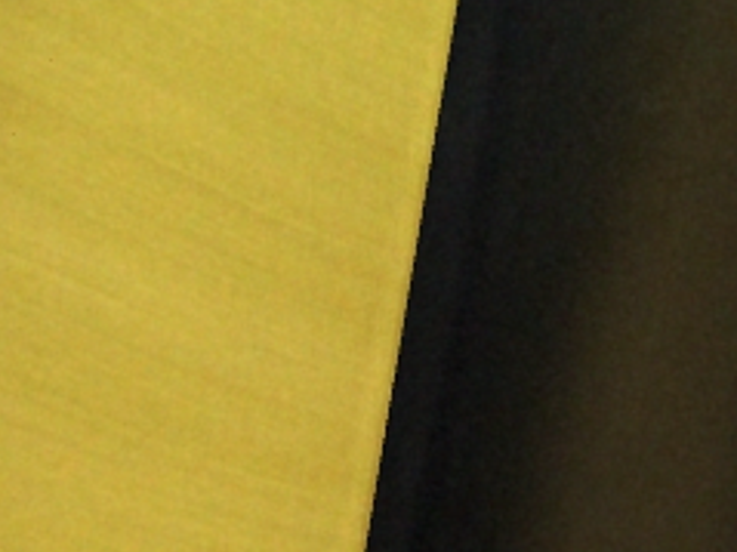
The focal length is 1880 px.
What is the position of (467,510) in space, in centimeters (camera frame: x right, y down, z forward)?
(2.9, 6.8, 55.7)

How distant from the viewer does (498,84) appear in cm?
64.2

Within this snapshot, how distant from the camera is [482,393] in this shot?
576mm

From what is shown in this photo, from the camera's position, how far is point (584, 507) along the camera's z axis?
483mm

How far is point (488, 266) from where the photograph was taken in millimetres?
603

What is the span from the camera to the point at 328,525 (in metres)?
0.510

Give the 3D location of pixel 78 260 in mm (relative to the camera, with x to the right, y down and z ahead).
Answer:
(-73, -4, 473)

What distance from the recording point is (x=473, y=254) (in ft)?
2.027

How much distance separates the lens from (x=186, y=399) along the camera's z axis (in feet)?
1.599

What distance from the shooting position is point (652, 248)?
0.498 meters

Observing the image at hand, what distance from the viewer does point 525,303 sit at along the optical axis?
1.873 feet
